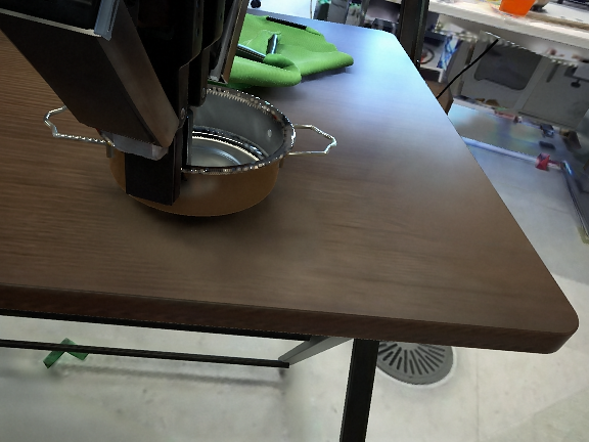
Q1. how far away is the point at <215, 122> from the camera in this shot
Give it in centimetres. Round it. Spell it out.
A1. twenty-seven centimetres

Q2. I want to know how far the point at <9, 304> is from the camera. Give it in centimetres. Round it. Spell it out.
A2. eighteen centimetres

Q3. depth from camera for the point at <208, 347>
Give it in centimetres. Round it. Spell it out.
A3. ninety-eight centimetres

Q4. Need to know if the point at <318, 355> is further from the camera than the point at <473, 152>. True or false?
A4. false

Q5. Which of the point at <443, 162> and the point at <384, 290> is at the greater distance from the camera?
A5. the point at <443, 162>

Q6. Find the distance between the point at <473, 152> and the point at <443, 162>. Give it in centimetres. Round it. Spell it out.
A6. one hundred seventy-five centimetres

